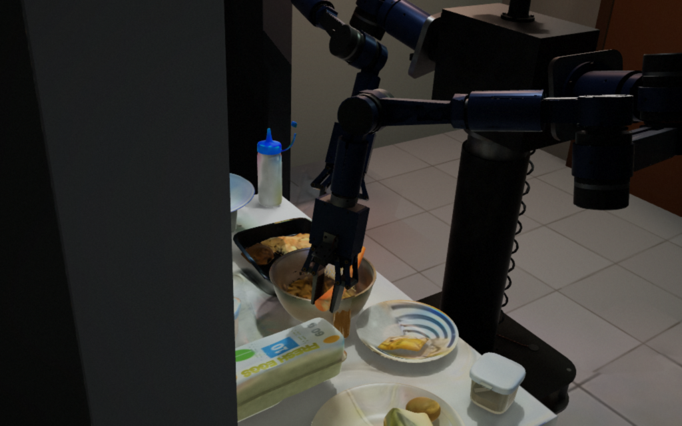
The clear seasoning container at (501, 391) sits 1.15 m from the camera.
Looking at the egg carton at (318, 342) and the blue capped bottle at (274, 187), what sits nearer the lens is the egg carton.
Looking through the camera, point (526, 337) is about 1.96 m away.
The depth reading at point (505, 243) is 1.67 m.
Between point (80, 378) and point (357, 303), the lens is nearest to point (80, 378).
